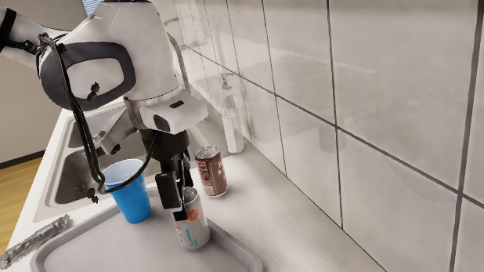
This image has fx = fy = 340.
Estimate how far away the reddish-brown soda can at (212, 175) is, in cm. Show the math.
Physical span ≈ 11.5 cm
Endpoints: (205, 146), (217, 196)
Span in the image = sqrt((217 - 205)^2 + (196 - 146)^2) = 51 px
Distance from the camera = focal length * physical span / span in the image = 340 * 11.5 / 51 = 76.7 cm
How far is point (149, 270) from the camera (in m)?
0.595
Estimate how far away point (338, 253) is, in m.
0.550
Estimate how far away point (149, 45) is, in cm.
44.6
